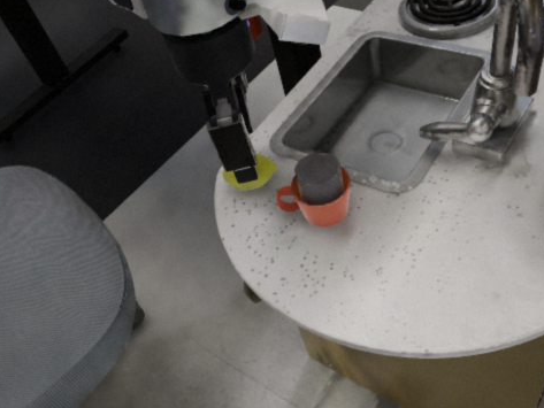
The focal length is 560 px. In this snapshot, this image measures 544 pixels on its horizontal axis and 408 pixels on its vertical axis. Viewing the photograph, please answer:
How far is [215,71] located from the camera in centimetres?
47.5

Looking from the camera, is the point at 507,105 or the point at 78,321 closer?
the point at 507,105

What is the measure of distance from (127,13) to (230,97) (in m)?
1.835

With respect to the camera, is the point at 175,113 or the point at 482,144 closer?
the point at 482,144

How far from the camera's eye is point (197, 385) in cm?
108.5

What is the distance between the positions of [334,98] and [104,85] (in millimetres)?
1312

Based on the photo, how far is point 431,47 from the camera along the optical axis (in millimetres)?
710

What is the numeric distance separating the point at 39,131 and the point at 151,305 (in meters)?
0.823

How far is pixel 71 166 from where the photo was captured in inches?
63.15

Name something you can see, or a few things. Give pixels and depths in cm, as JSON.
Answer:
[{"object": "tap lever", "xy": [482, 120], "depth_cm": 53.5}, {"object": "orange cup", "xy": [330, 218], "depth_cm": 54.5}, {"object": "grey cup", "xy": [327, 176], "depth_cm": 51.6}, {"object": "faucet", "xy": [530, 6], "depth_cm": 41.5}]

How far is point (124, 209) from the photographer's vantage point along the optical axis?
4.735 ft

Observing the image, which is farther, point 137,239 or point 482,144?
point 137,239

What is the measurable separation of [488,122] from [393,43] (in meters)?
0.248

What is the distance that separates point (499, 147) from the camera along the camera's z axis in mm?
557

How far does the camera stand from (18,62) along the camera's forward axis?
6.756ft

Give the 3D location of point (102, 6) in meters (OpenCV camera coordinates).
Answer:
(-0.667, -0.781, 2.216)

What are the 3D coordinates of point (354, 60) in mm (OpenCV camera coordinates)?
(109, -189, 736)

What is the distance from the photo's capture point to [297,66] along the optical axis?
1032 mm
